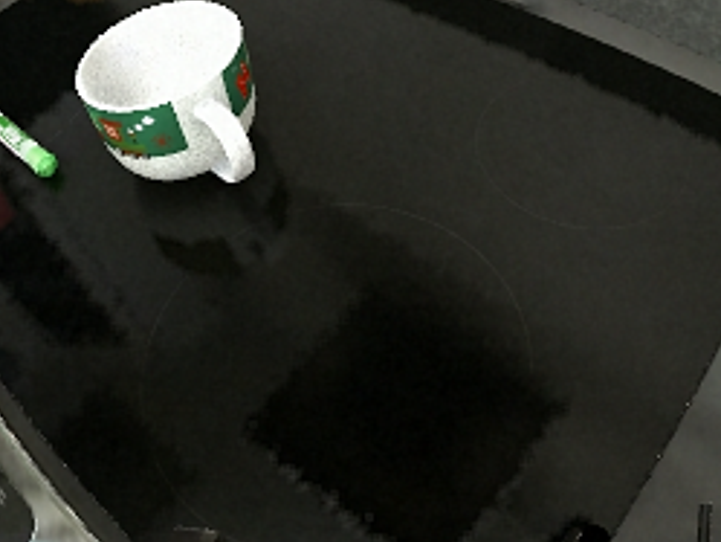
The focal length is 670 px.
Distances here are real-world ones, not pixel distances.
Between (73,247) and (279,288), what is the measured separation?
0.538 feet

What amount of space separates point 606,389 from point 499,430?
6.5 cm

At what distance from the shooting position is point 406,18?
22.26 inches

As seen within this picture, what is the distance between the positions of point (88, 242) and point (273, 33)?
25.1cm

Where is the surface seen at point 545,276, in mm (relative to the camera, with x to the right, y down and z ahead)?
(113, 4, 400)

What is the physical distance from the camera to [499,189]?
1.452ft

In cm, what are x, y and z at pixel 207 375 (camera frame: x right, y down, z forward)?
(-9.1, 6.2, 39.0)

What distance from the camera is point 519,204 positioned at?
0.434 meters

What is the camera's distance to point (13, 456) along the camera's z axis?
37.0cm

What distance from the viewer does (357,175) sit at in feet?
1.524

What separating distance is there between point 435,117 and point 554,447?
261mm

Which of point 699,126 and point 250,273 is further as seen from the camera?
point 699,126

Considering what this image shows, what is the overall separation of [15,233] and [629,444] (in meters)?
0.448

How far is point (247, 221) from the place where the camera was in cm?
45.3

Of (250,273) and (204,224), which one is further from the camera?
(204,224)

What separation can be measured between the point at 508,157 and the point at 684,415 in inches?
8.45

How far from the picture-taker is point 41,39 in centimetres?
62.7

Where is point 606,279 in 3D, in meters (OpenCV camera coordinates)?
(0.150, 0.007, 0.393)

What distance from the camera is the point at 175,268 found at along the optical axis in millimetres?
438

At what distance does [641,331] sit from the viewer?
14.55 inches
